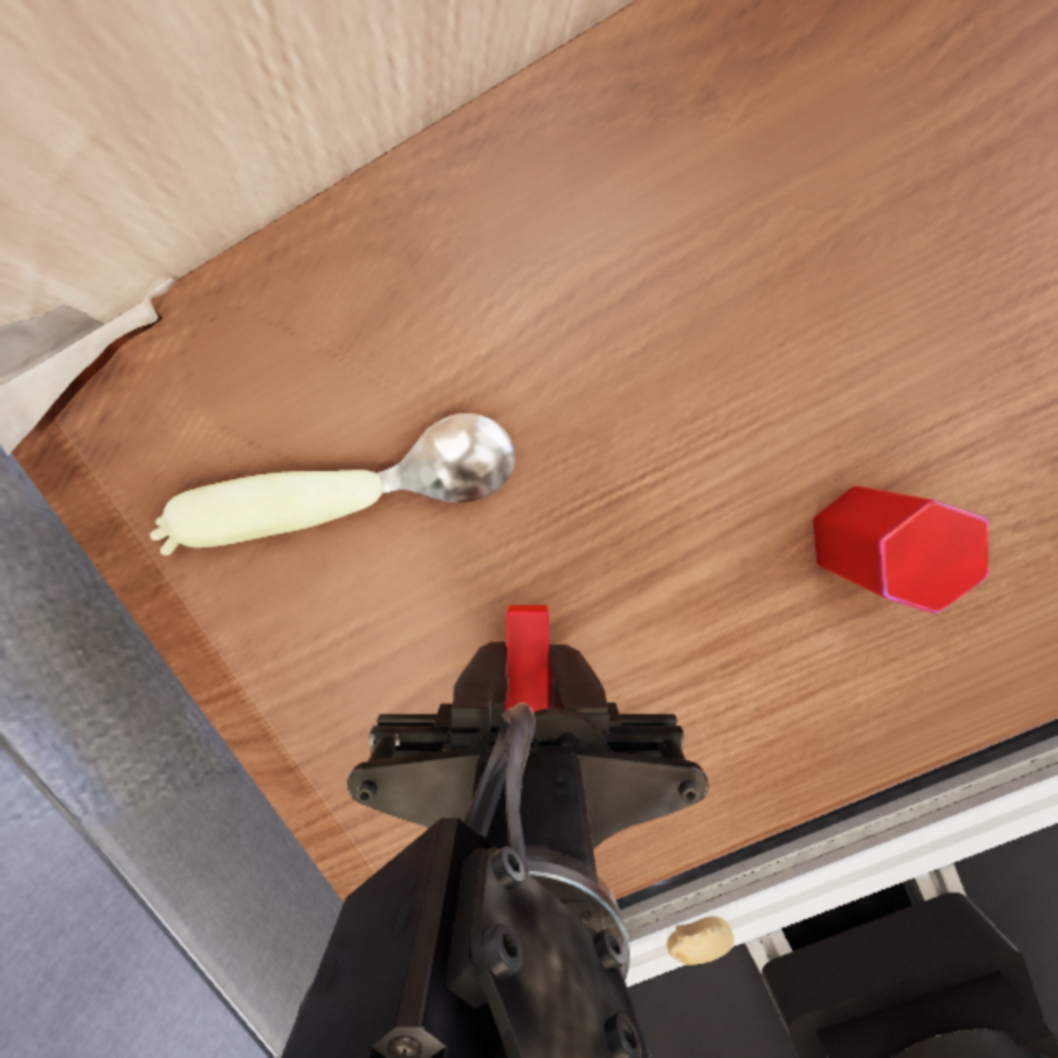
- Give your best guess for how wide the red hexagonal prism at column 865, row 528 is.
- Approximately 37 millimetres
